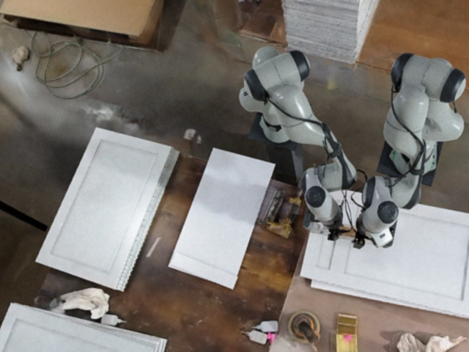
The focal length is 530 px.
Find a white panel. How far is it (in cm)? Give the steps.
Location: (224, 175)
Edges: (191, 205), (254, 226)
Span in pixels = √((254 − 191)² + (226 − 205)²) = 66 px
Physical span ≈ 29.4 cm
Distance from the camera = focal length × physical span ÷ span in pixels = 530 × 29.4 ÷ 66 = 236.1 cm
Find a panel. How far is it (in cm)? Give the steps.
Location: (101, 213)
Edges: (75, 275), (131, 136)
Span in pixels = √((131 − 75)² + (275 − 136)²) = 150 px
Physical span ≈ 65.2 cm
Distance from the camera = focal length × physical span ÷ span in pixels = 530 × 65.2 ÷ 150 = 230.4 cm
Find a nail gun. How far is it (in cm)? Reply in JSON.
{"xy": [268, 221], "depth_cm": 220.7}
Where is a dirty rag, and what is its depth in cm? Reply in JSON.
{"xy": [436, 343], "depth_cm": 192.8}
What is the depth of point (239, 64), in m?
3.545
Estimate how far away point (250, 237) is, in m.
2.223
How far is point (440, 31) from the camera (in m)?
2.981
